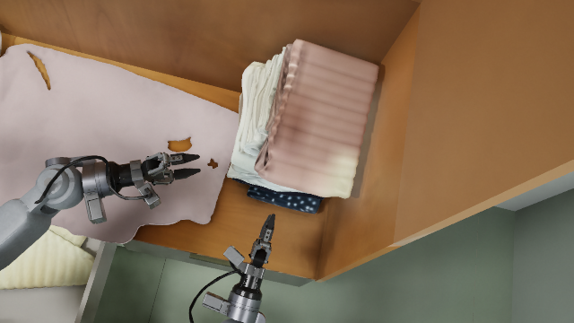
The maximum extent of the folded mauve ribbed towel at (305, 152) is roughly thirty-five centimetres.
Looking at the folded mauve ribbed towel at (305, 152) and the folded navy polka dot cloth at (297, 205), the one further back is the folded navy polka dot cloth.
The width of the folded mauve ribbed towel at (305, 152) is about twenty-two centimetres.
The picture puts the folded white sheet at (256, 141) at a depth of one hundred twenty-nine centimetres.
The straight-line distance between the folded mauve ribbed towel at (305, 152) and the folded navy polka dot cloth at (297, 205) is thirty-six centimetres.
